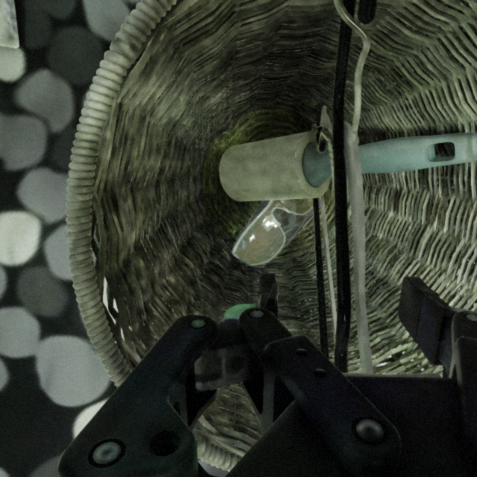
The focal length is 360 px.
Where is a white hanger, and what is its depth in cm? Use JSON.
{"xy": [354, 155], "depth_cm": 17.2}
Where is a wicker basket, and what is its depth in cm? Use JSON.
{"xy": [405, 45], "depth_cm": 23.8}
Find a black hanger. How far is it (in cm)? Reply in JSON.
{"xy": [340, 359], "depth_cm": 17.0}
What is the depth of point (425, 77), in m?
0.254
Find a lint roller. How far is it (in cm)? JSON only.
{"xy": [243, 168], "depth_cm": 36.1}
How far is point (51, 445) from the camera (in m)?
0.403
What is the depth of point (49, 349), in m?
0.375
